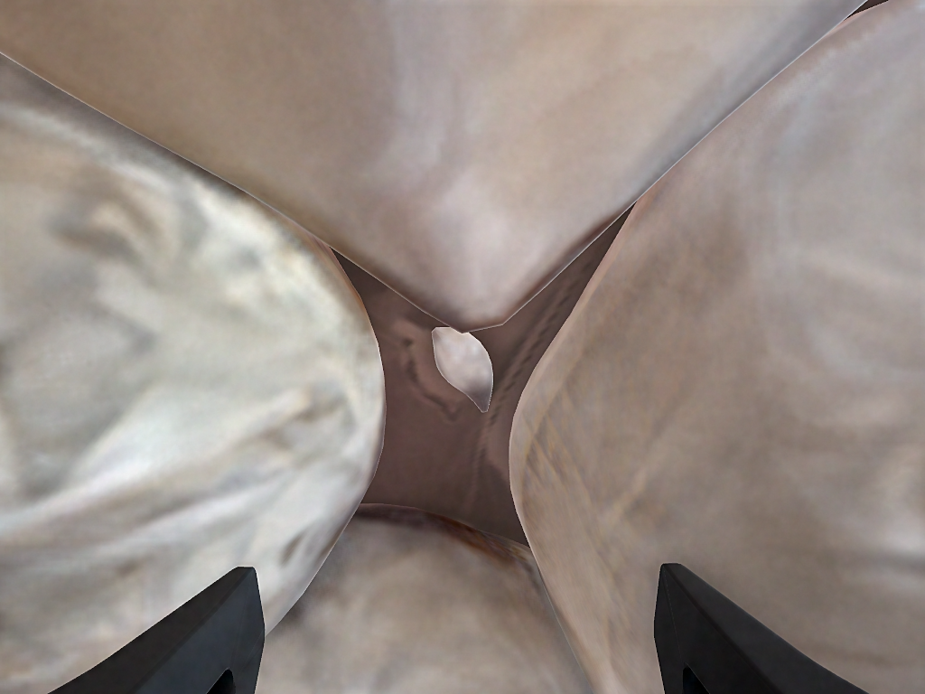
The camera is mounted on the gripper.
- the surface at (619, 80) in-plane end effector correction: right: 0.028 m, up: 0.073 m
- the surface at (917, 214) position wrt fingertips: right: 0.078 m, up: 0.052 m, forward: 0.035 m
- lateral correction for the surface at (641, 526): right
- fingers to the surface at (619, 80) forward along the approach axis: 0.048 m
